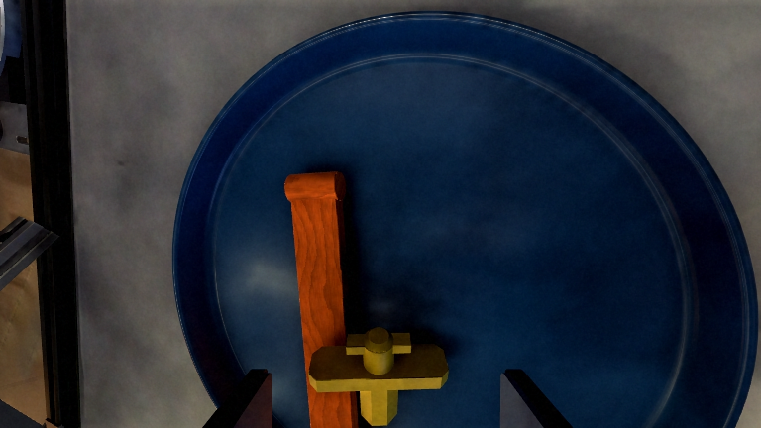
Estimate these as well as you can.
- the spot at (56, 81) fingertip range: 294 millimetres
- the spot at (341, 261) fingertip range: 57 millimetres
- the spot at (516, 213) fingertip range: 92 millimetres
